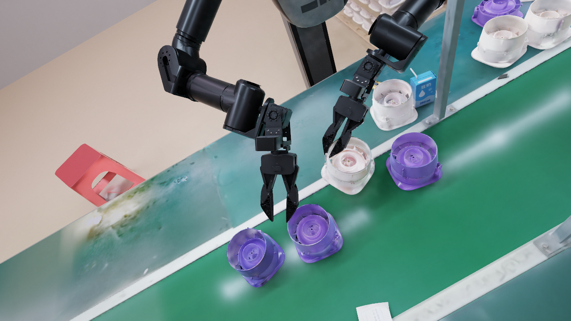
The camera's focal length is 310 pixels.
Query: depth from camera for the white ring at (349, 176)
Use cm. A rough figure will do.
Result: ~84 cm
Query: Find the distance between pixel (236, 224) and the camera. Use cm. A rough figure will do.
Result: ~100 cm
Query: Between pixel (352, 307) and pixel (534, 72), which is at greater depth?
Result: Pixel (534, 72)
Query: Where along the depth axis is pixel (375, 280), counting from the camera in cm? A rough figure will do.
Result: ~79 cm
Query: camera to pixel (442, 248) distance pls
Use cm. A rough figure will do.
Result: ~78 cm
Query: quick q: pixel (435, 265) under 200 cm from the cam? Return a boolean.
Result: True
Query: Depth reading at pixel (559, 258) in cm? A rough figure will do.
Result: ~69 cm
